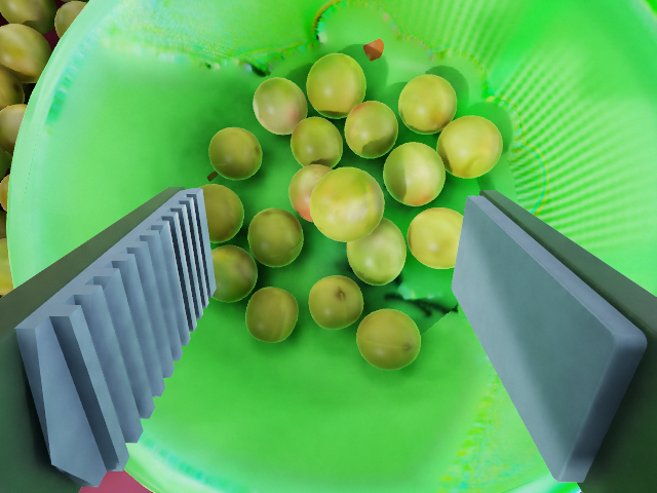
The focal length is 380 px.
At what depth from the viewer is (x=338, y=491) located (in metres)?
0.13

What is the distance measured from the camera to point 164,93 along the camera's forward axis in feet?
0.69

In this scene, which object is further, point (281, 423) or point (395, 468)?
point (281, 423)

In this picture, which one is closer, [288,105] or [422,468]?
[422,468]

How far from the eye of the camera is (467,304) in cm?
7.7

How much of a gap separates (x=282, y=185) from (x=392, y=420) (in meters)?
0.15

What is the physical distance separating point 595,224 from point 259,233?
16.2 cm

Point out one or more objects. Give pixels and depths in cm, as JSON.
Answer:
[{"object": "yellow plum", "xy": [461, 146], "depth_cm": 20.4}]

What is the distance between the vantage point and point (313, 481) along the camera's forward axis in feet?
0.44

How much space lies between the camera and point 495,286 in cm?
6.4

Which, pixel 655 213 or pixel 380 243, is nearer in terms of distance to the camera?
pixel 655 213

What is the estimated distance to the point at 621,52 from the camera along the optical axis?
0.16m

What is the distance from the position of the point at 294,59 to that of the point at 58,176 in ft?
0.50

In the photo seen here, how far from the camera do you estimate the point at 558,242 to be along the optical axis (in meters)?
0.06

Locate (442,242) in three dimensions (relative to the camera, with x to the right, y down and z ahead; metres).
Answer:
(0.058, -0.002, 0.192)

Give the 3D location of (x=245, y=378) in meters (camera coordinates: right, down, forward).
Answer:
(-0.043, 0.069, 0.199)

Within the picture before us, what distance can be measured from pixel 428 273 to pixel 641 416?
0.619 feet

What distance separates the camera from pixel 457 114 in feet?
0.78
